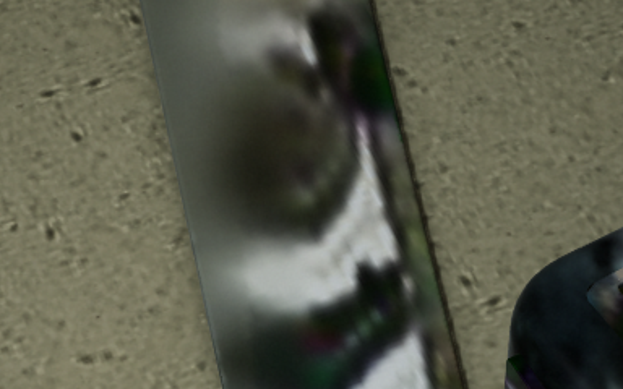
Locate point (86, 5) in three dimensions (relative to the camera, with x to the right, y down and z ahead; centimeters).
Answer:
(-13.3, -11.2, 149.9)

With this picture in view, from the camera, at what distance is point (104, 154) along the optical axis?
56.30 inches

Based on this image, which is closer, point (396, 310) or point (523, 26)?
point (396, 310)

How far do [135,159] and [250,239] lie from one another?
0.092 metres

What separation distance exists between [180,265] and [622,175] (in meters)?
0.253

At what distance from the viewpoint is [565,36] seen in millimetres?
1476

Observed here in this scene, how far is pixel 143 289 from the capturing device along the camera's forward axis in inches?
54.05

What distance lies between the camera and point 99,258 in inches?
54.57

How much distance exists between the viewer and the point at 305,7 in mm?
1483

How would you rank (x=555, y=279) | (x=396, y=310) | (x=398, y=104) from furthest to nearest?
1. (x=398, y=104)
2. (x=396, y=310)
3. (x=555, y=279)

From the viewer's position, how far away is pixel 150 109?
1.449 metres

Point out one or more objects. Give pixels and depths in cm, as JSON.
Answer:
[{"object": "reflective rectangular slab", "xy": [265, 149], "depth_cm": 141.9}]

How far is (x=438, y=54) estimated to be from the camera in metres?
1.470

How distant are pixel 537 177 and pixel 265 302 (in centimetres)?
17.6

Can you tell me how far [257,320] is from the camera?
1348mm

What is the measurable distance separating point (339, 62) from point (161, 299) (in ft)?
0.614

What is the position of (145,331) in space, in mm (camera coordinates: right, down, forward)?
(-90, 74, 1356)
